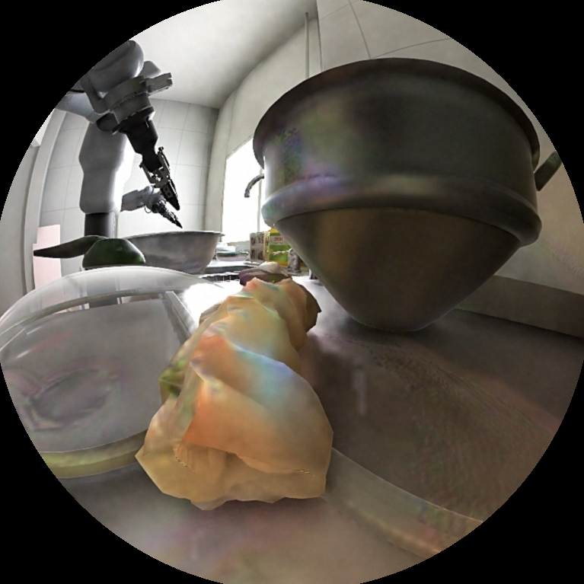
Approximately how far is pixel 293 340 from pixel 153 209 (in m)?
1.018

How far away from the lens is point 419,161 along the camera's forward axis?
0.206 ft

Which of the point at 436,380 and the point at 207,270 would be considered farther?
the point at 207,270

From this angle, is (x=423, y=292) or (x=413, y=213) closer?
(x=413, y=213)

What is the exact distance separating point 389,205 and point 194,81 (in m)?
2.556

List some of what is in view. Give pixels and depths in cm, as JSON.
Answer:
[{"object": "dark metal pot", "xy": [441, 260], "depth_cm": 9.1}, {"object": "dark round metal container", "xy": [447, 126], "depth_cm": 5.2}]

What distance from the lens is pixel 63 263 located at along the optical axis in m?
1.072

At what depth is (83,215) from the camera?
1133 mm

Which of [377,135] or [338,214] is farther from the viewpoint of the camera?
[338,214]

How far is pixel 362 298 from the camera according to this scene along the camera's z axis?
0.478 feet

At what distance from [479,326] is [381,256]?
0.182 m

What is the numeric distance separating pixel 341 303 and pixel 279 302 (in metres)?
0.098

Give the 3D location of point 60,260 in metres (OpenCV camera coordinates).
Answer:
(-2.183, -0.300, 1.041)

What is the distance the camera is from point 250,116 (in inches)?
45.98

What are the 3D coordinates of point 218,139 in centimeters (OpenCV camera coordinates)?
(-78.9, -162.7, 169.4)

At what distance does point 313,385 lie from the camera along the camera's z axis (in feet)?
0.309

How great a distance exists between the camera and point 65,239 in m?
1.049

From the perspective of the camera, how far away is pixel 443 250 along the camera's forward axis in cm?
8.6
